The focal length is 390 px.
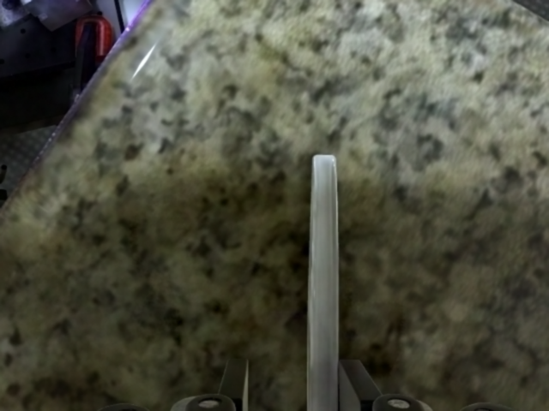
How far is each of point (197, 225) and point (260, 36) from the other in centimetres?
7.6

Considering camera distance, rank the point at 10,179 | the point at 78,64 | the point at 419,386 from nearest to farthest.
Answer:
the point at 419,386 → the point at 78,64 → the point at 10,179

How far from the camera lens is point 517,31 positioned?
150 millimetres

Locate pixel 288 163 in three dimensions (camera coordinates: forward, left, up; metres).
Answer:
(0.146, -0.005, 0.016)

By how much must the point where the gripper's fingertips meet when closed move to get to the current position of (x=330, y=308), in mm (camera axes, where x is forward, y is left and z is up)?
(3, -13, 27)

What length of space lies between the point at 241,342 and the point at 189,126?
0.270 ft

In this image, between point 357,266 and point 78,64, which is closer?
point 357,266

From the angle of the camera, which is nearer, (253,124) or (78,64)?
(253,124)

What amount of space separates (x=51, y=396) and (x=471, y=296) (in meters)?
0.155

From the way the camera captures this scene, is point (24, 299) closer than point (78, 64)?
Yes

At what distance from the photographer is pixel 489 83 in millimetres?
148

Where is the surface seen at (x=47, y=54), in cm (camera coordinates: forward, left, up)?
(37.2, 21.6, 14.4)

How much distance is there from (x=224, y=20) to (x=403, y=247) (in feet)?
0.362

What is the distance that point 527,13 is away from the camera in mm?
153

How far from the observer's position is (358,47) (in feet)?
0.490

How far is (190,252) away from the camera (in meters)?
0.144

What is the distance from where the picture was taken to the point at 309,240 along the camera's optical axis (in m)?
0.144

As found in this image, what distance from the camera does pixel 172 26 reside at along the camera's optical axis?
151 millimetres

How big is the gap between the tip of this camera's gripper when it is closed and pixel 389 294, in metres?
0.047

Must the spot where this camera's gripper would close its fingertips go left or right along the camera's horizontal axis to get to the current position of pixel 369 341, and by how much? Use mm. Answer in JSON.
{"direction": "right", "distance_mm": 27}

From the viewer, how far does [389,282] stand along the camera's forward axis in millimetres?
142

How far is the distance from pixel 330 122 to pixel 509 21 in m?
0.080

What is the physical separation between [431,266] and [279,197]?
0.061 m

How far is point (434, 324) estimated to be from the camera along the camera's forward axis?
141 mm

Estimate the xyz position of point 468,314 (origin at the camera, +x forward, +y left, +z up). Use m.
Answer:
(0.141, -0.070, -0.040)

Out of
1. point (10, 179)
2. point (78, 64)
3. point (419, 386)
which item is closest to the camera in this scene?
point (419, 386)
